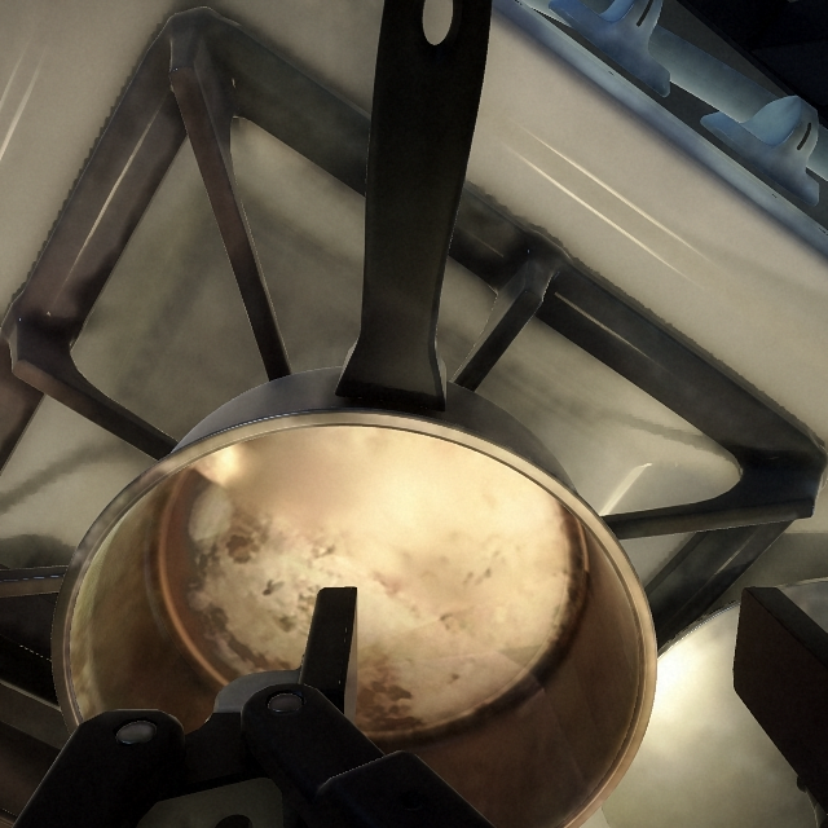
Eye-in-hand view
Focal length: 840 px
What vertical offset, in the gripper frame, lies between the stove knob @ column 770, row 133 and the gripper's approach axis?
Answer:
10.6 centimetres up.
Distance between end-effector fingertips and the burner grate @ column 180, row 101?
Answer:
The gap is 16.0 centimetres.
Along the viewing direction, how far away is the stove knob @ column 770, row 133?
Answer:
31.4 centimetres from the camera.
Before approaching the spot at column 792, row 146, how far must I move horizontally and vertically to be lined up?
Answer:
Roughly 11.5 centimetres to the right and 10.0 centimetres up.
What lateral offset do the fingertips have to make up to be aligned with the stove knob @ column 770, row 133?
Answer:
11.3 centimetres to the right or so.
